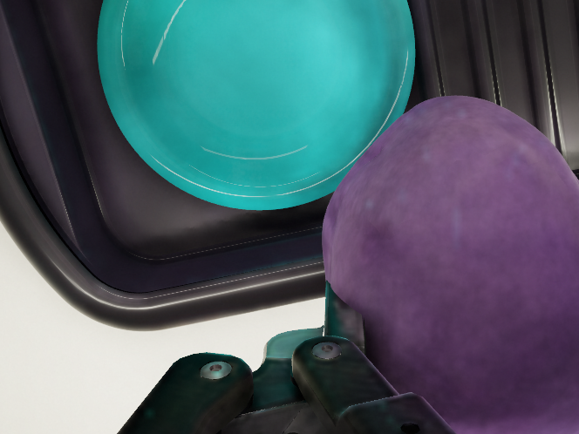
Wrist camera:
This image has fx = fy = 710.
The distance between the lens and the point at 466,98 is 14.3 cm.
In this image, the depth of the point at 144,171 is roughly 24.7 cm.
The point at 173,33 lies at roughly 23.0 cm from the camera.
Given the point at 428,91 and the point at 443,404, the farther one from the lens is the point at 428,91.
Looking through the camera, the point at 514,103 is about 23.5 cm away.
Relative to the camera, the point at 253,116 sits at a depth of 23.7 cm.
